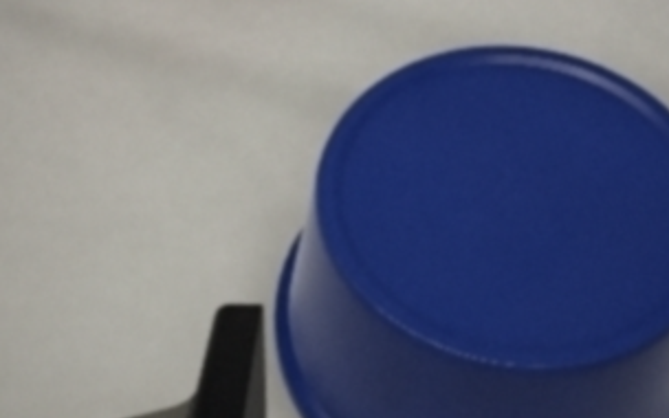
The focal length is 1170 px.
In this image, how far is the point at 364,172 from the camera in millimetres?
180

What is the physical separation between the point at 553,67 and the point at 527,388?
5.8 cm

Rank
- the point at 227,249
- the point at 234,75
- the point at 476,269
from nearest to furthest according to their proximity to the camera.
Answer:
the point at 476,269, the point at 227,249, the point at 234,75

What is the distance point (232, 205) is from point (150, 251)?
1.8 cm

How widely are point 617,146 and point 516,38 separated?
74 mm

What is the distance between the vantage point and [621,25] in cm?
25.5

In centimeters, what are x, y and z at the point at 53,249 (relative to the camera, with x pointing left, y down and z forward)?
(5.3, 0.8, 21.9)

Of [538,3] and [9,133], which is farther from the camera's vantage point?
[538,3]

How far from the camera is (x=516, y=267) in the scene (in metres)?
0.170

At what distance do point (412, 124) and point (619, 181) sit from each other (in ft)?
0.108

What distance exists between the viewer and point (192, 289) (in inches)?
8.42

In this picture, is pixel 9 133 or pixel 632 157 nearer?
pixel 632 157

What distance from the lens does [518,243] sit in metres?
0.172

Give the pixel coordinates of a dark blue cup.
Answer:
(546, 342)

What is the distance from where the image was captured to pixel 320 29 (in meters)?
0.254

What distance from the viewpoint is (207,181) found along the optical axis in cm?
22.9

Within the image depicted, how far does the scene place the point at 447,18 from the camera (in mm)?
256

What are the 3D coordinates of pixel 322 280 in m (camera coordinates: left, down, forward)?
(0.002, 0.011, 0.176)
